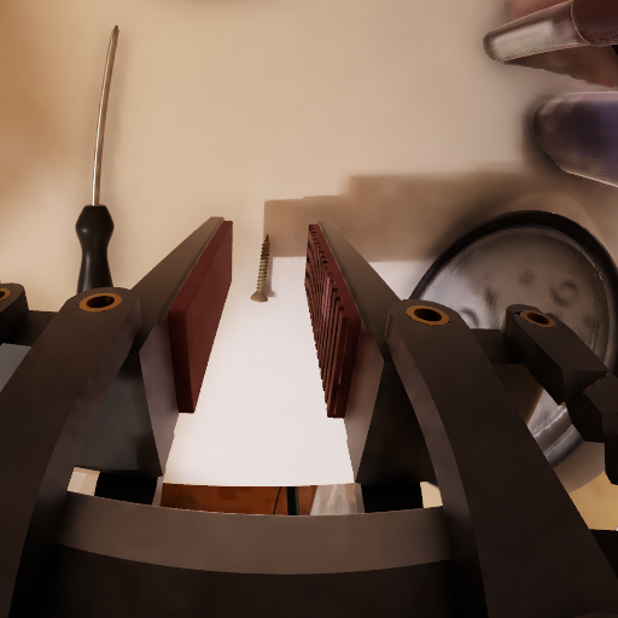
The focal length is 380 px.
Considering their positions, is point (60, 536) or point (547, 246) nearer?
point (60, 536)

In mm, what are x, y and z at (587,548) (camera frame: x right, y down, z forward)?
(19, 16, 17)

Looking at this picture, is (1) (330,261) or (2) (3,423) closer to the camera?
(2) (3,423)

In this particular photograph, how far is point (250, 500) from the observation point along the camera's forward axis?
163.7 cm

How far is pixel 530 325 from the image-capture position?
0.163ft

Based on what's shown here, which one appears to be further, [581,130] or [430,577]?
[581,130]

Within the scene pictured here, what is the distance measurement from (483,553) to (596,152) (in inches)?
5.73

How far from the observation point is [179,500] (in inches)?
63.57

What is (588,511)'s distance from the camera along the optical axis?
0.201 metres

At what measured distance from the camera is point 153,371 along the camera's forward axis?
51 mm

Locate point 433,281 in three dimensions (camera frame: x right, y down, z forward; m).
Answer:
(0.053, -0.011, 0.156)

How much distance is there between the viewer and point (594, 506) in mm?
203

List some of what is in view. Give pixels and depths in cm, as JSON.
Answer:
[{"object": "purple bottle", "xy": [614, 122], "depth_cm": 8.7}, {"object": "screwdriver", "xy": [92, 243], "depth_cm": 12.8}, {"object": "slender tube", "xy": [525, 40], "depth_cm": 9.5}]

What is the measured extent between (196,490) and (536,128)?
1830mm

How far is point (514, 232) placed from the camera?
0.128 meters

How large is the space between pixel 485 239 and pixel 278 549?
14.4 cm

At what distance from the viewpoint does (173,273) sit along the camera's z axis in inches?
2.75
